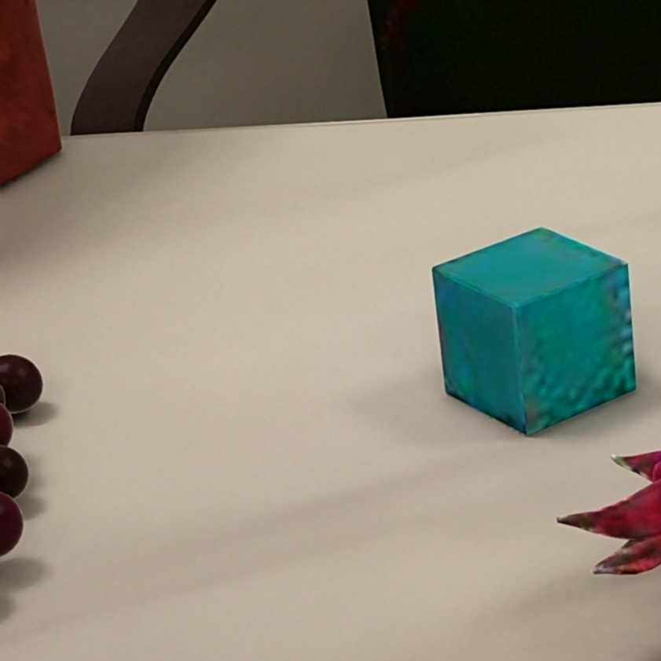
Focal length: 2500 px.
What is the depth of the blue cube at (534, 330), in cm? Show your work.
True span ~ 5.6 cm
Edge pixels: (439, 341), (631, 320)
Span in the image = sqrt((631 - 439)**2 + (341 - 320)**2) = 193 px
Distance = focal length * true span / span in the image = 2500 * 5.6 / 193 = 72.5 cm
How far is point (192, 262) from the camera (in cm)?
84.1
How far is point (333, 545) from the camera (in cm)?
65.6
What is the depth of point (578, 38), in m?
1.477
